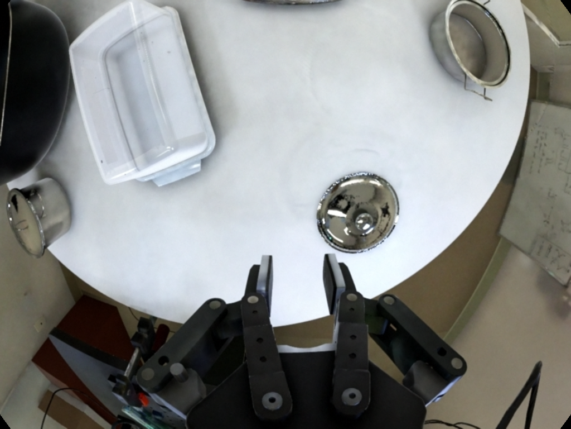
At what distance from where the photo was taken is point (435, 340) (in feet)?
0.261

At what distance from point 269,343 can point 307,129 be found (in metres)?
0.183

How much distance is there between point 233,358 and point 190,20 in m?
0.500

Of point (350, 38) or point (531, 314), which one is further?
point (531, 314)

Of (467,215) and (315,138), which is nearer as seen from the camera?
(315,138)

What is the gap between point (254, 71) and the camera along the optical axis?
19.0 cm

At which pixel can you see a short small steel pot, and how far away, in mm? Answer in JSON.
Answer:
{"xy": [473, 44], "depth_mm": 164}

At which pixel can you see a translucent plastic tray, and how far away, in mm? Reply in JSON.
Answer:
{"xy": [177, 174], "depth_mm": 208}

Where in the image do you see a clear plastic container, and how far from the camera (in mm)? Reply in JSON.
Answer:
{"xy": [153, 128], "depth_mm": 137}

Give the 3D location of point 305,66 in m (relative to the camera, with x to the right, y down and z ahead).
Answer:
(0.018, -0.134, 0.189)

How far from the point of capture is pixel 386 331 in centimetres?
10.8

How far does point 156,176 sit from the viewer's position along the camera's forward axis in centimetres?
20.6

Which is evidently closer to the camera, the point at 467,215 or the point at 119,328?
the point at 467,215

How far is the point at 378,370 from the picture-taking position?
0.073 m

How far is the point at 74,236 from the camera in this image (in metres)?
0.257

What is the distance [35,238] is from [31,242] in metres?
0.019

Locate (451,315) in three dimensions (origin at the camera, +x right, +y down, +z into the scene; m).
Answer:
(1.193, 0.724, 1.333)

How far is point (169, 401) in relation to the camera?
0.061 meters

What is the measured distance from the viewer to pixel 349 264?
270mm

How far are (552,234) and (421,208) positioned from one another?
1.298 meters
